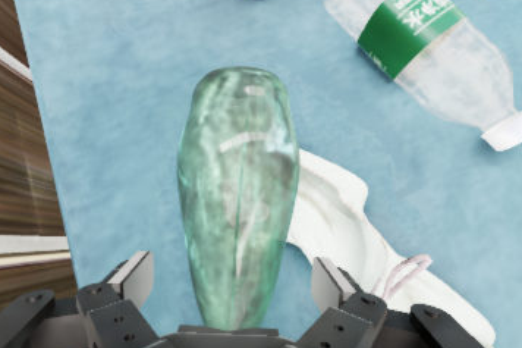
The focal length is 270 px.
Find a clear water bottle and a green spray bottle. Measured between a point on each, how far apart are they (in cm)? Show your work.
Clear water bottle: at (428, 30), depth ≈ 22.5 cm
Green spray bottle: at (244, 226), depth ≈ 17.3 cm
Gap in the image plane ≈ 22.3 cm
Depth gap = 22.5 - 17.3 = 5.2 cm
Total distance = √(gap in the image plane² + depth gap²) = √(22.3² + 5.2²) = 22.9 cm
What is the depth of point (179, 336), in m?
0.08
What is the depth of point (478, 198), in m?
0.26
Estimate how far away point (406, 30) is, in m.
0.23
